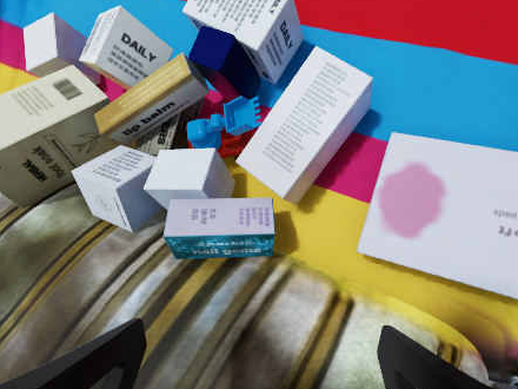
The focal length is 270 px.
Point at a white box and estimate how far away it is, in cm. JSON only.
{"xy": [128, 208], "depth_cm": 18.6}
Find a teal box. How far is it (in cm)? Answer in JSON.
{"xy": [198, 226], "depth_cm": 16.6}
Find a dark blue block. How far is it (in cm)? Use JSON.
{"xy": [228, 55], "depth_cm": 16.9}
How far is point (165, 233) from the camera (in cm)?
16.3
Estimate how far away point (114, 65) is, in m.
0.18
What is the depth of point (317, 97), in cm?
16.3
